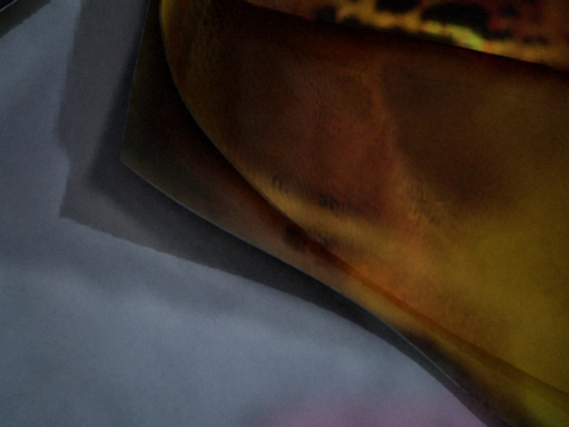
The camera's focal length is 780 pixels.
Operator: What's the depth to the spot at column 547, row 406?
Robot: 134 millimetres
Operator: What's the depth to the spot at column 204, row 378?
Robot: 140 millimetres
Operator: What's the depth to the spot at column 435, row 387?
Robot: 139 millimetres
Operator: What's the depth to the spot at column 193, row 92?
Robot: 117 millimetres
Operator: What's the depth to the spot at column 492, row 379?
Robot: 136 millimetres
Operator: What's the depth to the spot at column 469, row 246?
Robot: 138 millimetres
